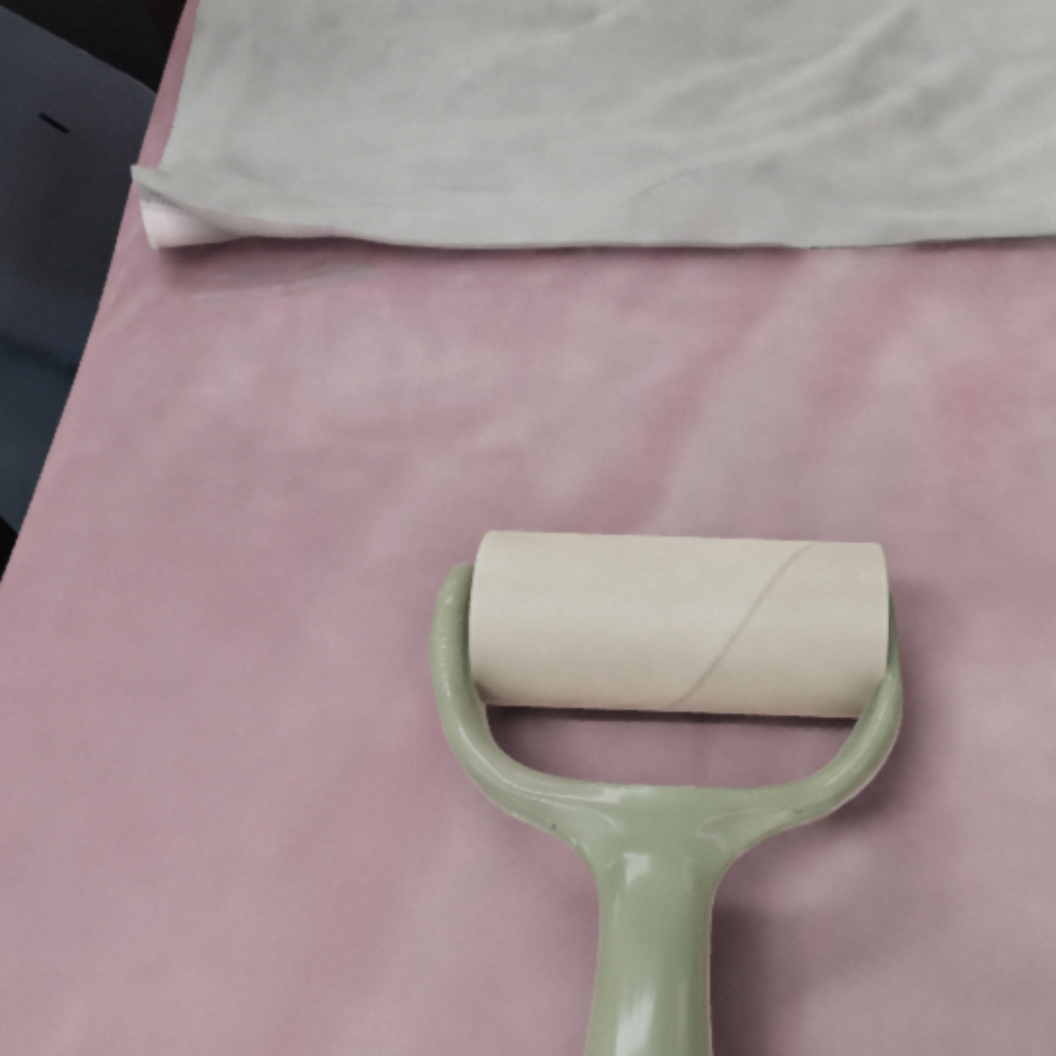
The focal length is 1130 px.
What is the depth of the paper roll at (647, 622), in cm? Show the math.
Real span ≈ 9.8 cm
Endpoints: (469, 617), (888, 631)
Span in pixels = √((888 − 469)² + (631 − 617)²) = 419 px
Depth = focal length × real span ÷ span in pixels = 1130 × 9.8 ÷ 419 = 26.4 cm
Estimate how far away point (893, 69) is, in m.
0.427
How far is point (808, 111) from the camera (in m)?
0.410
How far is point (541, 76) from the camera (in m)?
0.424
